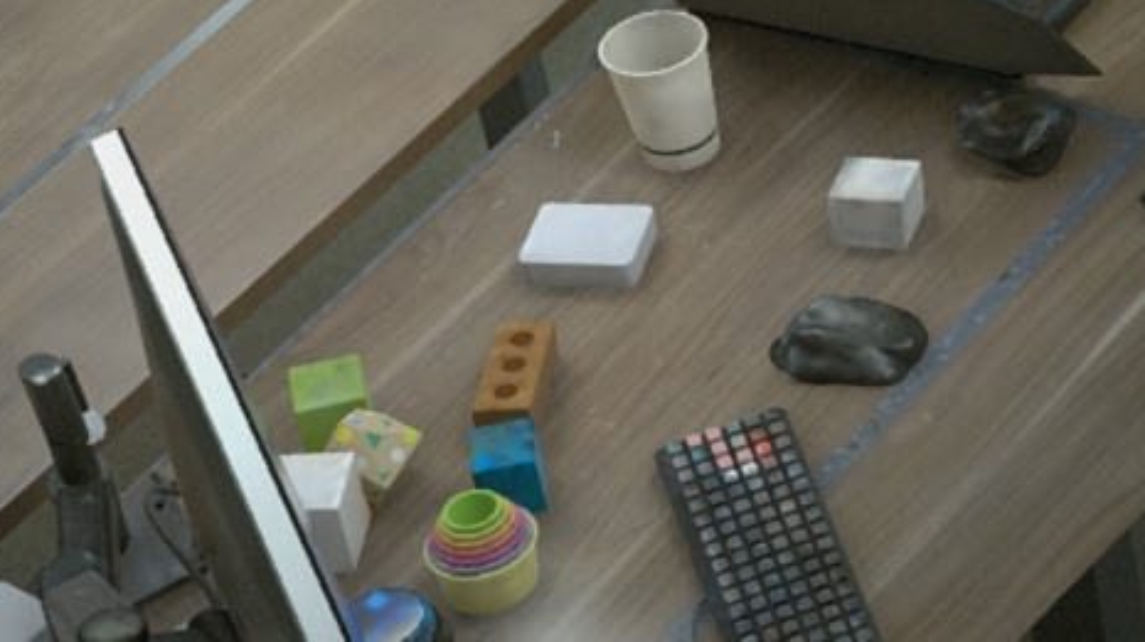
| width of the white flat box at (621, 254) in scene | 0.3 ft |
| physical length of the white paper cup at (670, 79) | 0.4 ft |
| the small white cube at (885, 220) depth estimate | 11.7 ft |
